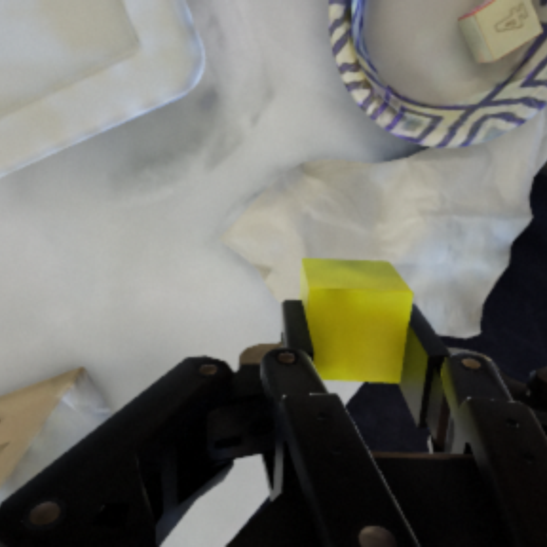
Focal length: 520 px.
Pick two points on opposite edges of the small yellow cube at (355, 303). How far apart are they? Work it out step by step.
Actual size ~ 3.9 cm
Edge pixels: (352, 381), (357, 260)
Size in the image = sqrt((357 - 352)**2 + (381 - 260)**2) = 121 px
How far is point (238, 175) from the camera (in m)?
0.366
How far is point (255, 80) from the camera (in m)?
0.344
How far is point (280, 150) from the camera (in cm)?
35.9
